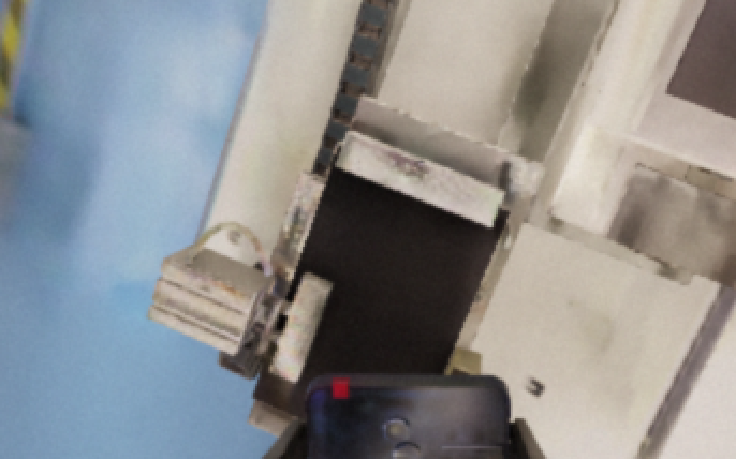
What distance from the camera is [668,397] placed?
33.9 cm

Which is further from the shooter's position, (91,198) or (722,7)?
(91,198)

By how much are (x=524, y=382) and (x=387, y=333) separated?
14.7 centimetres

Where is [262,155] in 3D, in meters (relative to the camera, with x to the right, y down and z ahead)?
(-0.074, -0.060, 0.373)

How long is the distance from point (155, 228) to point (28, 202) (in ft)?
1.19

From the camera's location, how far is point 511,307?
35.3 centimetres

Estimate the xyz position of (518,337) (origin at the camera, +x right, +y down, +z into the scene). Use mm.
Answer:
(117, 78, 358)

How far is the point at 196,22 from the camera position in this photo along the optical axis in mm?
1148

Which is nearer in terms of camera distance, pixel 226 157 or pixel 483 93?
pixel 483 93

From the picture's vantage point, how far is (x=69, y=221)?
4.573ft

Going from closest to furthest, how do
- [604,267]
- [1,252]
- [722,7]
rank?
[722,7] → [604,267] → [1,252]

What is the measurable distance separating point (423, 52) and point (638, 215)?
0.17 metres

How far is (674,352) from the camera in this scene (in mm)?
330

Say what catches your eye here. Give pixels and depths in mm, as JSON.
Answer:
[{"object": "fixture", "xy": [415, 279], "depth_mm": 271}]

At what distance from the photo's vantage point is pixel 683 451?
32.9 centimetres

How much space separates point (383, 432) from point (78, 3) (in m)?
1.40

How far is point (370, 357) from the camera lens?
29.0 centimetres

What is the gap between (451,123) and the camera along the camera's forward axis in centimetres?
31.2
